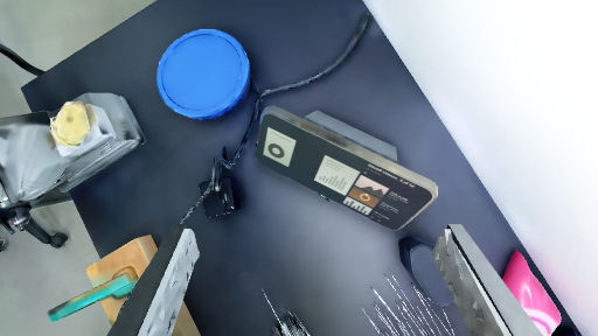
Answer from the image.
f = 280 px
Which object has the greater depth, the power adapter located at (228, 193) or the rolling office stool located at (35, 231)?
The rolling office stool
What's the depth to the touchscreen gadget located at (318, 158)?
Around 0.252 m
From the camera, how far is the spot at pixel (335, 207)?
Around 0.302 m
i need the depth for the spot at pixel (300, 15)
Around 0.320 m
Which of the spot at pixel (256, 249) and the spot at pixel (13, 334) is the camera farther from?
The spot at pixel (13, 334)
